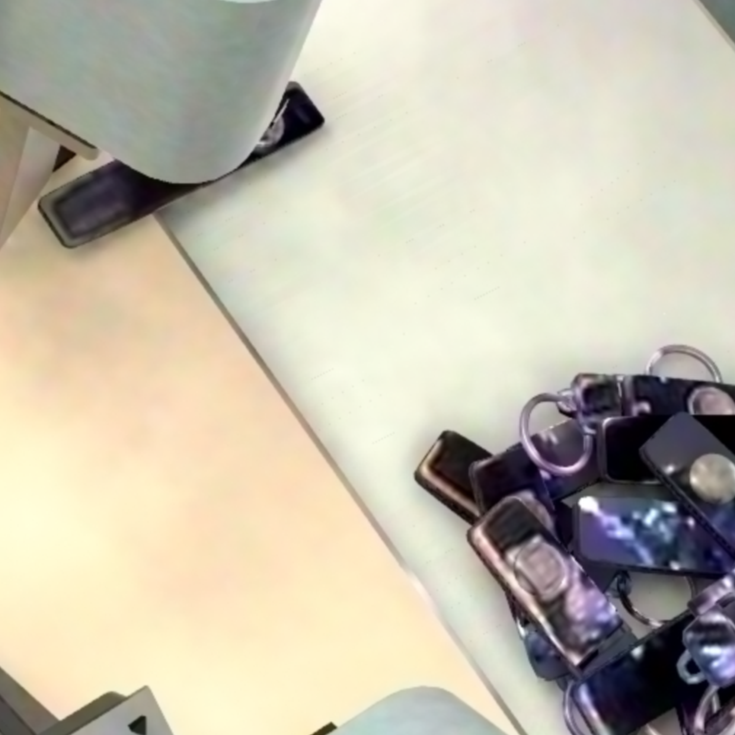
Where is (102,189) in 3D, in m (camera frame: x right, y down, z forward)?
(-0.076, -0.051, 0.658)

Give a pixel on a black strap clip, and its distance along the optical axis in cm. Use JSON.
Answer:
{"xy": [585, 409], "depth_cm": 64.4}

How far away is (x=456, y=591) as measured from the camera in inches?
25.31

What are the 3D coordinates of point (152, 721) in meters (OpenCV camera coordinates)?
(-0.042, 0.068, 0.444)

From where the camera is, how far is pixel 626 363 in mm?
681

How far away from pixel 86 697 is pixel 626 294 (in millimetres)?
205

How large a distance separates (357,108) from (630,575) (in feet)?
0.54

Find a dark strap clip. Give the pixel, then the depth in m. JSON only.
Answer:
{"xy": [684, 473], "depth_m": 0.632}

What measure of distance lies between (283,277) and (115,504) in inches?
3.51

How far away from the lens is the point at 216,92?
46.3cm

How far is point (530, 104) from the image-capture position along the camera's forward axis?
70.9 cm

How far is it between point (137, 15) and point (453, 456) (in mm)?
236

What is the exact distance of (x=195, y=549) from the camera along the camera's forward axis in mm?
625

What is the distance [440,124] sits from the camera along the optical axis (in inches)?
27.56

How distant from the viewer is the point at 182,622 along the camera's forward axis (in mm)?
617

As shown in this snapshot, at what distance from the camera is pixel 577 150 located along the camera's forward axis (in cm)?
70.6
